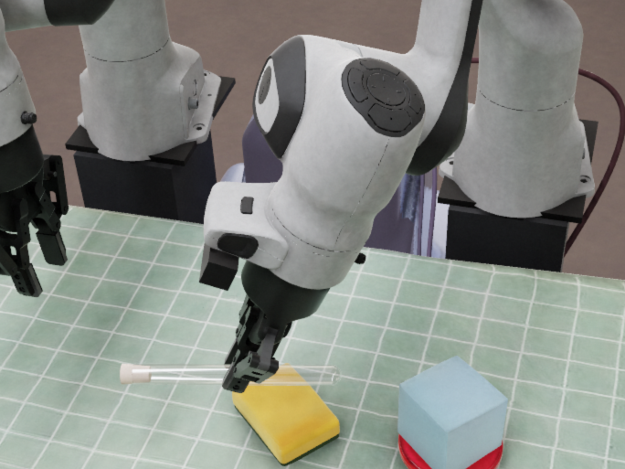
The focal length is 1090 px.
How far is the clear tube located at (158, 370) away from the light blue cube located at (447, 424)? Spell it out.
twenty-seven centimetres
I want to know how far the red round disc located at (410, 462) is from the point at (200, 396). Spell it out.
twenty-three centimetres
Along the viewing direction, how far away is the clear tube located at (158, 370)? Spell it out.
one hundred two centimetres
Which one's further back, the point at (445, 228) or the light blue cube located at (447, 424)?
the point at (445, 228)
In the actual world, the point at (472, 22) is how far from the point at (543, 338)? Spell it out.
thirty-nine centimetres
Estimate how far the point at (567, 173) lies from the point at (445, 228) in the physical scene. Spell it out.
fifty-six centimetres
